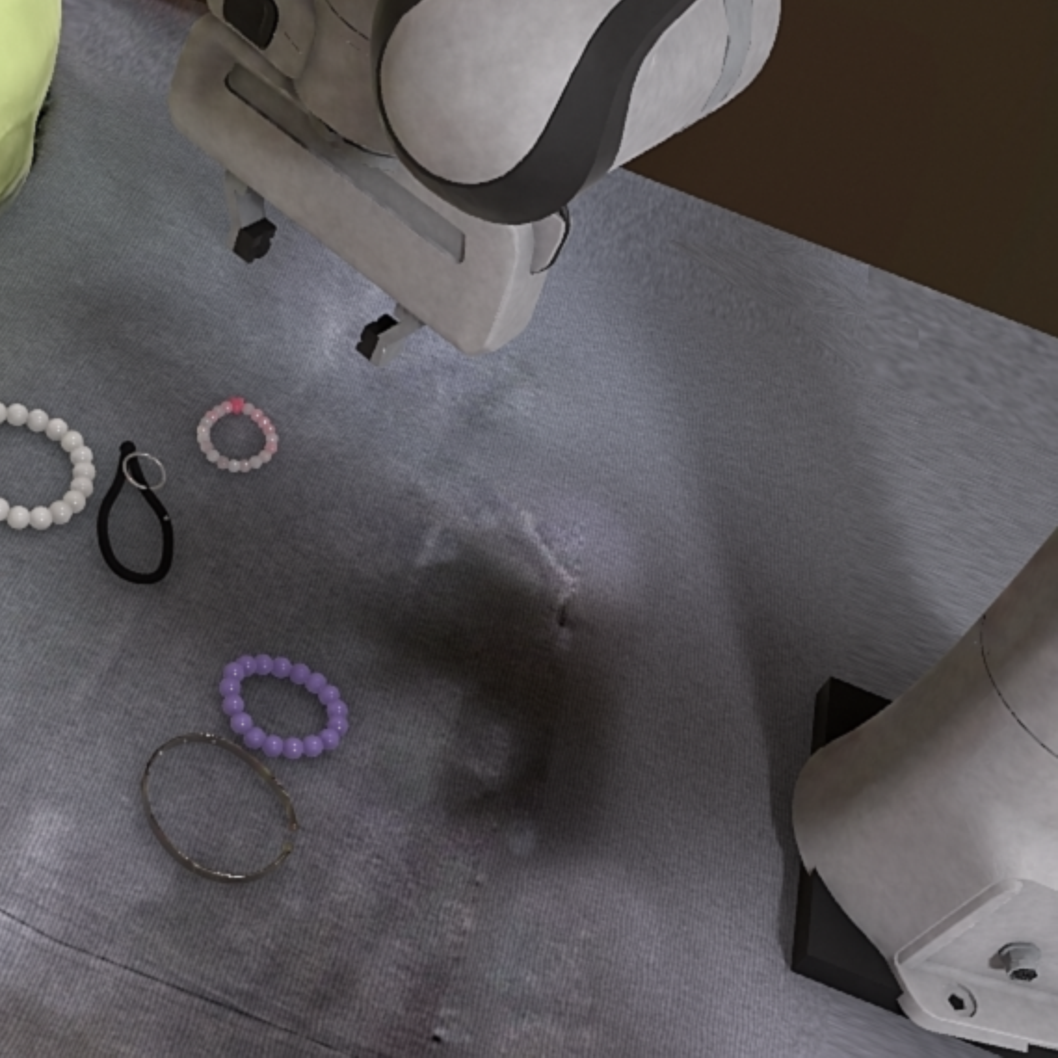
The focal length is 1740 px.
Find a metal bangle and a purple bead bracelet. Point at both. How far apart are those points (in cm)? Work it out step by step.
Metal bangle: pixel (170, 846), depth ~ 72.4 cm
Purple bead bracelet: pixel (229, 703), depth ~ 77.7 cm
Offset in the image plane ~ 5.8 cm
Depth offset = 77.7 - 72.4 = 5.3 cm
Total distance = sqrt(offset in the image plane**2 + depth offset**2) = sqrt(5.8**2 + 5.3**2) = 7.9 cm
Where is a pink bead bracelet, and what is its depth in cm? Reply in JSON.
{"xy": [235, 465], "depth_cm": 88.4}
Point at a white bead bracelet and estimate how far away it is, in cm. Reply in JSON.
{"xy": [52, 514], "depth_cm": 82.6}
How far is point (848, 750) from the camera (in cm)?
81.2
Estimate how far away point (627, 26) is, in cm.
55.0
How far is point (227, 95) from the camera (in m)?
0.796
